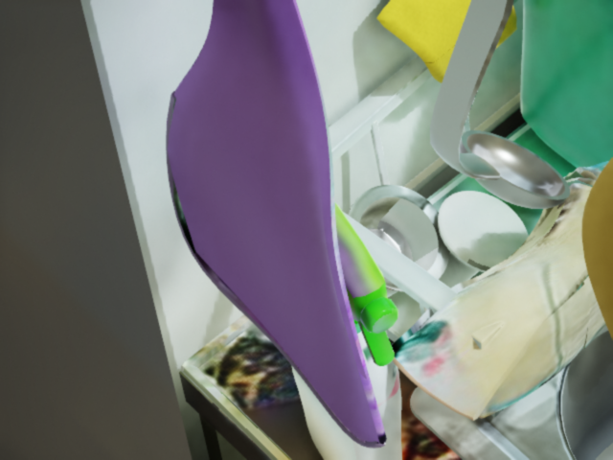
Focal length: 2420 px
please estimate depth for the small steel ladle at 510,159
=> Roughly 1.05 meters from the viewpoint.
Hey, which is nearer the camera, the spot at pixel 28,426 or the spot at pixel 317,56?
=> It looks like the spot at pixel 317,56 is nearer.
So how far is the spot at pixel 317,56 from the small steel ladle at 510,159?
=> About 0.33 meters apart.
What's the distance from my viewpoint to the spot at pixel 259,81?
=> Close to 1.09 meters.
Which one's further back, the spot at pixel 34,308 or the spot at pixel 469,344?
=> My answer is the spot at pixel 34,308.
Where along the depth axis is the spot at pixel 489,97, counting from the camera?
=> 1.54 meters, roughly.
I need to know if the spot at pixel 121,392 is closer than 2 meters to the camera. Reply YES or NO.
=> YES
